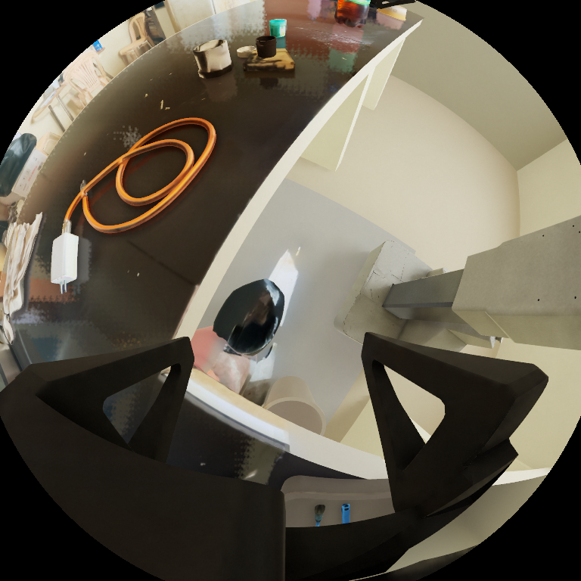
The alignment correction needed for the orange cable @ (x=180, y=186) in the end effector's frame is 10.9 centimetres to the left and 9.8 centimetres up.
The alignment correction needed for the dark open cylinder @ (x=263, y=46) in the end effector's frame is 3.4 centimetres to the left and 35.1 centimetres up.
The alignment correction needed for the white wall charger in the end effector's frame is 28.9 centimetres to the left and 6.2 centimetres up.
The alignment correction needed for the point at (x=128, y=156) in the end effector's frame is 20.3 centimetres to the left and 15.9 centimetres up.
